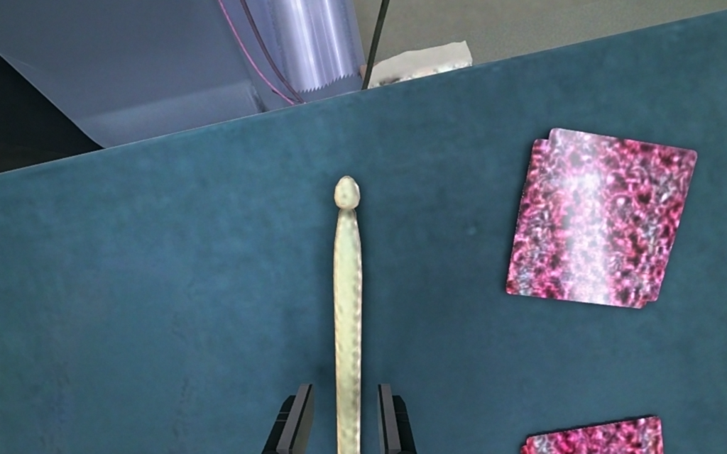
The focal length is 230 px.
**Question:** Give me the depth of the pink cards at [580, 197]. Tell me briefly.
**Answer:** From where the picture was taken, the pink cards at [580, 197] is about 133 millimetres away.

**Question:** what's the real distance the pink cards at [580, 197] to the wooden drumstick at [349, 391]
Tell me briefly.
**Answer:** Between the pink cards at [580, 197] and the wooden drumstick at [349, 391], the distance is 174 millimetres.

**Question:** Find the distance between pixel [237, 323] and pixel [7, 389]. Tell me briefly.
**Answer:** The distance from pixel [237, 323] to pixel [7, 389] is 158 millimetres.

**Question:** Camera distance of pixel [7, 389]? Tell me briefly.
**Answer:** The range from the camera to pixel [7, 389] is 148 millimetres.

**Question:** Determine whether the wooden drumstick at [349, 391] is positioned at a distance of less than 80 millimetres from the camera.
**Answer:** No

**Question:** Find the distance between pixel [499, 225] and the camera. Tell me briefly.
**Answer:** Pixel [499, 225] appears at a camera distance of 138 millimetres.

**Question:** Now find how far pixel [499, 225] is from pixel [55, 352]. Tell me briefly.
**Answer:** The distance of pixel [55, 352] from pixel [499, 225] is about 290 millimetres.

